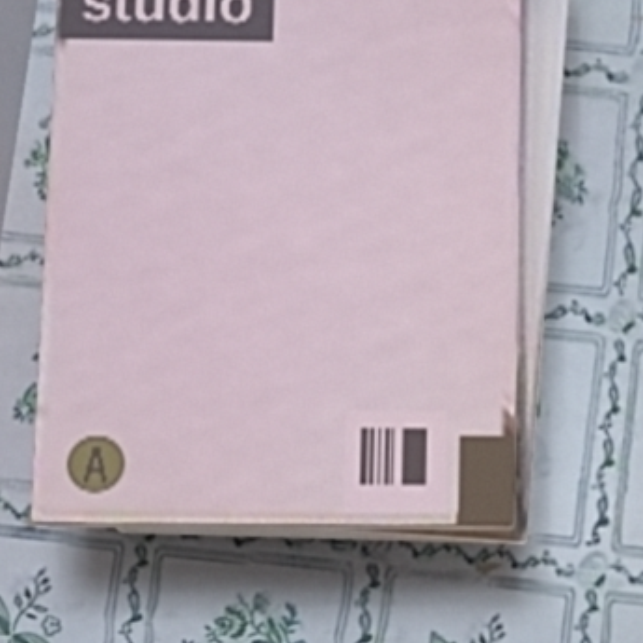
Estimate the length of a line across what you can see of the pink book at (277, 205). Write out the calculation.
Physical size ~ 16.6 cm
Edges: (46, 202), (517, 209)
Size in the image = sqrt((517 - 46)**2 + (209 - 202)**2) = 471 px
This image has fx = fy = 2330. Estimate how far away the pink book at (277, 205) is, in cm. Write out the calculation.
Distance from the camera = focal length * physical size / size in the image = 2330 * 16.6 / 471 = 82.1 cm
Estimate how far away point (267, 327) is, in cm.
81.4
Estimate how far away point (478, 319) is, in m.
0.817
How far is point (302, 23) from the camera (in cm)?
83.5
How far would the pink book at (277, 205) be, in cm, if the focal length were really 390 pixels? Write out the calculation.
Distance from the camera = focal length * physical size / size in the image = 390 * 16.6 / 471 = 13.7 cm
